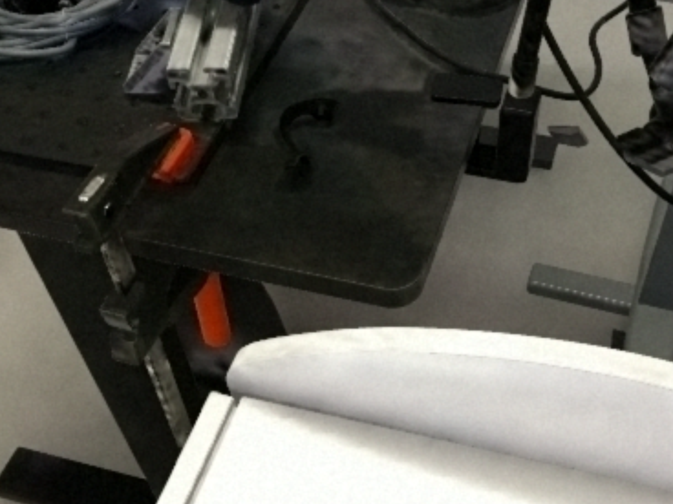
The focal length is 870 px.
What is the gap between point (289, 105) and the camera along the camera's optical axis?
1.968ft

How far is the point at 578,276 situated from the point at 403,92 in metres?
0.83

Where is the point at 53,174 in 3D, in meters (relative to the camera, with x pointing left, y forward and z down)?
(0.176, 0.569, -0.048)

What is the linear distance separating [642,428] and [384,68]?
1.397 ft

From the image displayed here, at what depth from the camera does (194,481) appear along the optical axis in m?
0.27

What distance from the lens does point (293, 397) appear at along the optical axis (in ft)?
0.95

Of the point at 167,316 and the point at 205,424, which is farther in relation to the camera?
the point at 167,316

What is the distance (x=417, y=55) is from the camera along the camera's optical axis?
62.8cm

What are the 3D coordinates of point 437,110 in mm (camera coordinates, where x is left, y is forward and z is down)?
(-68, 585, -94)

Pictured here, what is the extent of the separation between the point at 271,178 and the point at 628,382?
35.7 cm

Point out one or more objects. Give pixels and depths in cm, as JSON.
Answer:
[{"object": "coiled grey cable", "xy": [92, 13], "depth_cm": 62.2}]

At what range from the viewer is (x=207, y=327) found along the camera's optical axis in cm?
65.6

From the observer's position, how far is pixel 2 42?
626mm

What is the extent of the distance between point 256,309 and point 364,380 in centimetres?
79.0

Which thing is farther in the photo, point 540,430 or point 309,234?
point 309,234

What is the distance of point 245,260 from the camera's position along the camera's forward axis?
0.51 m

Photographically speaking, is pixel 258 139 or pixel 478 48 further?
pixel 478 48

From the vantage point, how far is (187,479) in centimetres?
27.2
